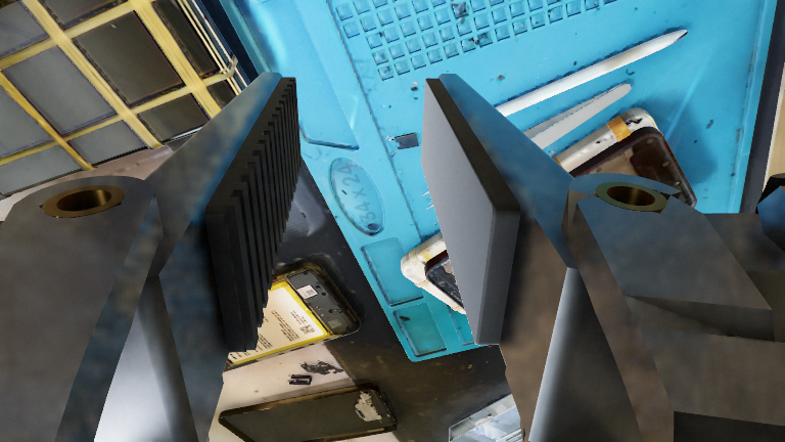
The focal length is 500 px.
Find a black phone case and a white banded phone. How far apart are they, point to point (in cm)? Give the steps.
Black phone case: at (366, 408), depth ≈ 43.7 cm
White banded phone: at (634, 122), depth ≈ 25.4 cm
Offset across the image ≈ 25.8 cm
Depth offset = 43.7 − 25.4 = 18.3 cm
Distance = √(offset across the image² + depth offset²) = √(25.8² + 18.3²) = 31.6 cm
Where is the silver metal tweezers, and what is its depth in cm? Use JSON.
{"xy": [567, 121], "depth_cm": 25.5}
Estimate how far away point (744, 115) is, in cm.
26.7
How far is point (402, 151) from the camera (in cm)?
26.9
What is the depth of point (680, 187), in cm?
27.6
